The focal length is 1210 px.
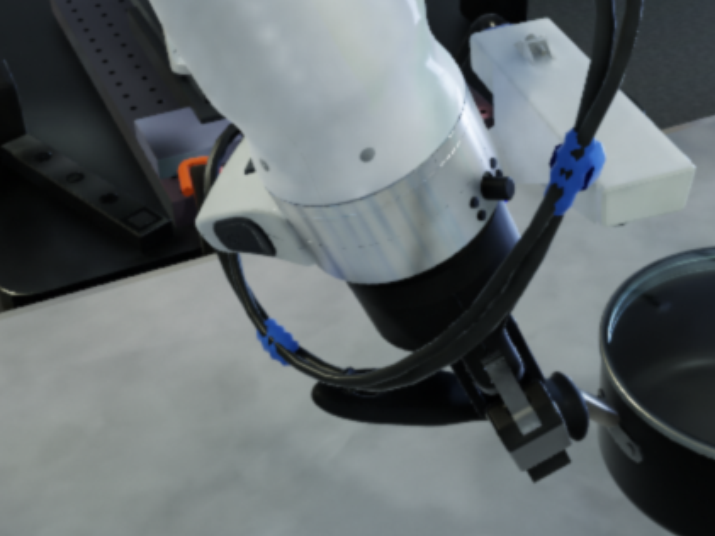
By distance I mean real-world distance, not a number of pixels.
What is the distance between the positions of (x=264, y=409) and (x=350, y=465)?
7.6cm

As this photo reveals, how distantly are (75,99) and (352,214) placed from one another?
2.557ft

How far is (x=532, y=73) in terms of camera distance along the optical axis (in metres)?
0.518

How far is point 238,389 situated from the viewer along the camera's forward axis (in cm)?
80.0

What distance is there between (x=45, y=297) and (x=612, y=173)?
1.915 ft

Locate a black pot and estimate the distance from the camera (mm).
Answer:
(647,475), 614 mm

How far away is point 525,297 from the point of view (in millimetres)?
864

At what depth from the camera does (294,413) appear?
0.780 m

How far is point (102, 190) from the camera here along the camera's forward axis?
100.2 centimetres

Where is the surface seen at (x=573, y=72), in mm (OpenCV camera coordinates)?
(92, -84, 517)

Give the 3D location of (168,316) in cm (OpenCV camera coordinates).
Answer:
(-13.3, 3.4, 86.2)

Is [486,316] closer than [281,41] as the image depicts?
No

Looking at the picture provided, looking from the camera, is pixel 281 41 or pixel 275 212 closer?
pixel 281 41

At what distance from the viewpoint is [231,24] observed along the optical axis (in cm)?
38.9

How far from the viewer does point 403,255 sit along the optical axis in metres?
0.460

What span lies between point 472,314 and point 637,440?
0.201 metres

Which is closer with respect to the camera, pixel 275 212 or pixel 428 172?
pixel 428 172

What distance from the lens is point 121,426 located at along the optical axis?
0.777 meters
